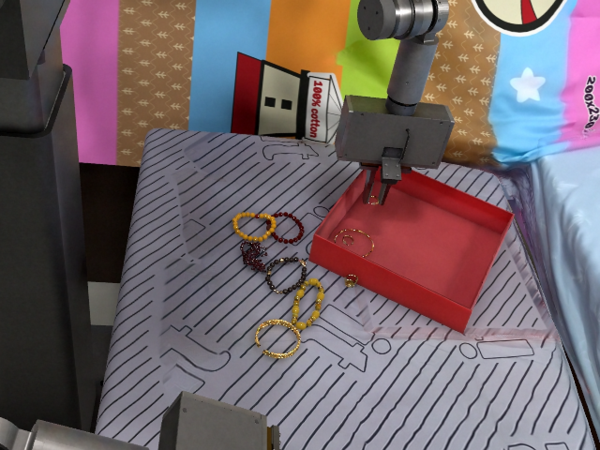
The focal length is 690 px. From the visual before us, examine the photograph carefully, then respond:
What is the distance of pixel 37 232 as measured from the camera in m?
0.820

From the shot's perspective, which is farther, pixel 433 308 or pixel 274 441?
pixel 433 308

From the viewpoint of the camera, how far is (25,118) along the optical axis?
72.4 cm

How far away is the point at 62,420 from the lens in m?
1.088

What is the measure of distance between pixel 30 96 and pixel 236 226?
1.293ft

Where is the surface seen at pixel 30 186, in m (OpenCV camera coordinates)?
(-0.302, -0.044, 0.773)

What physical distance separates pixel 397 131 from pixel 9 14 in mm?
538

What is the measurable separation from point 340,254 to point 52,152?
413mm

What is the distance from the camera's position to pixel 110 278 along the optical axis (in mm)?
1568

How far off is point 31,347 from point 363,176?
1.846ft

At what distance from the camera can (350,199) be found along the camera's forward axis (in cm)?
109.7

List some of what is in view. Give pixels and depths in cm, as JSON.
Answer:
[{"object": "red box", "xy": [436, 271], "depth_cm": 103.5}, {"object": "dark brown bead bracelet", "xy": [269, 268], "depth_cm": 97.6}, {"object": "gold cuff bracelet", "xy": [258, 343], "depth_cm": 87.5}, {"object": "dark red bead strand", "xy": [250, 263], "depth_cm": 97.0}, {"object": "yellow oval bead bracelet", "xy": [301, 291], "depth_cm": 95.6}, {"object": "red bead bracelet", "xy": [299, 223], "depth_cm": 106.4}]

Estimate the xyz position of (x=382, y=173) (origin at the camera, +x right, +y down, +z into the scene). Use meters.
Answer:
(0.117, -0.073, 0.980)

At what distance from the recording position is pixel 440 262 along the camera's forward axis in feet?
3.452

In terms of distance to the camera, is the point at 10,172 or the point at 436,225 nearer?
the point at 10,172

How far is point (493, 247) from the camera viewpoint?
3.598ft

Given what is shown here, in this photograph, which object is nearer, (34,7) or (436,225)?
(34,7)

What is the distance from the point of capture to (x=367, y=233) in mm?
1075
